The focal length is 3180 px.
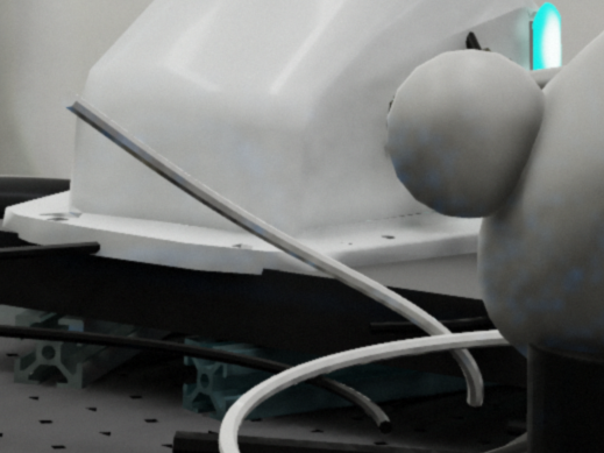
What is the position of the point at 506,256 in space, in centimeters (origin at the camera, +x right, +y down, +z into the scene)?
(5.2, 0.8, 80.5)

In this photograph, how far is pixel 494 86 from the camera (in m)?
0.800

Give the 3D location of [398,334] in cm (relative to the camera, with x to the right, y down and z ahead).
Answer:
(3.2, 3.6, 105.0)

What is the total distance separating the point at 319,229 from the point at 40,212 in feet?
0.345

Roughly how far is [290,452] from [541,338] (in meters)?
0.209

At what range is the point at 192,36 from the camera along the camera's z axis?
1127mm

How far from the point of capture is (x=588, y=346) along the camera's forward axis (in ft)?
2.628

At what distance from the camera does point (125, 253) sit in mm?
1096

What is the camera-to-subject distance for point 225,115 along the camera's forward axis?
1.101 metres

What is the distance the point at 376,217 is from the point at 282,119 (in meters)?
0.057

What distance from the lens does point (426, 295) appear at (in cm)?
104.2

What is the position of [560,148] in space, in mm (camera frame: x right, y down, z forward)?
(64, -19, 783)

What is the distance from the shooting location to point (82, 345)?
3.681 feet

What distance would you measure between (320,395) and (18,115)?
58.42 inches

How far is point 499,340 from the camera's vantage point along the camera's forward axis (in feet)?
3.318

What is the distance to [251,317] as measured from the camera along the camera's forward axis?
1082 millimetres
